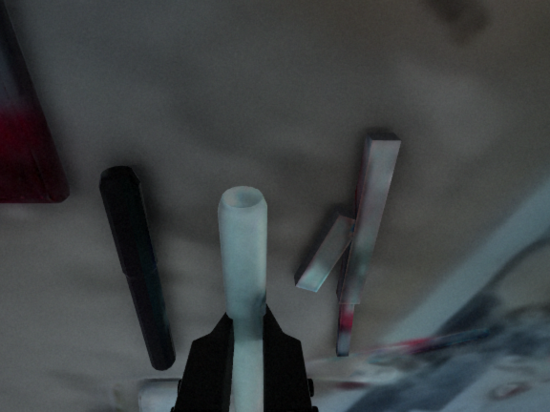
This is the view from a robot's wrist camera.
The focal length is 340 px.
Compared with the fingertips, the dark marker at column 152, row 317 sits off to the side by 5.1 cm to the left.
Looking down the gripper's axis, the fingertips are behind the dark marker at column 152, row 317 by 1.9 cm.
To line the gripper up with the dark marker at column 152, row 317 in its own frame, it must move 2.1 cm down.
